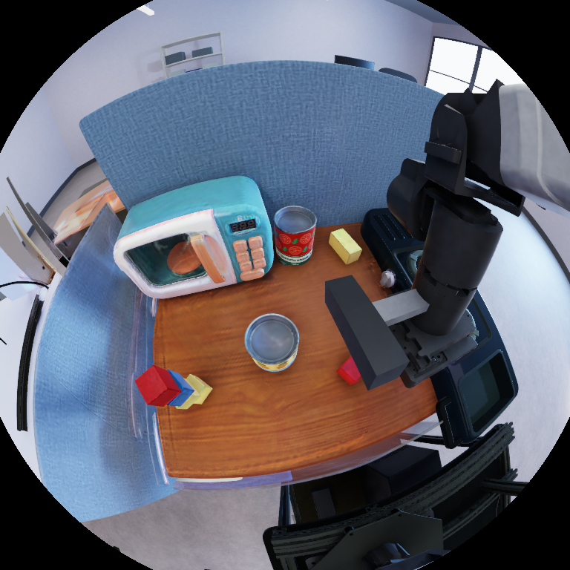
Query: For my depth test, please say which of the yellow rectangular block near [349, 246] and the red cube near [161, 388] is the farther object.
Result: The yellow rectangular block.
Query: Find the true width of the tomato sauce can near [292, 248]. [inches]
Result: 2.5 inches.
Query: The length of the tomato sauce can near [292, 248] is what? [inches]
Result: 4.0 inches.
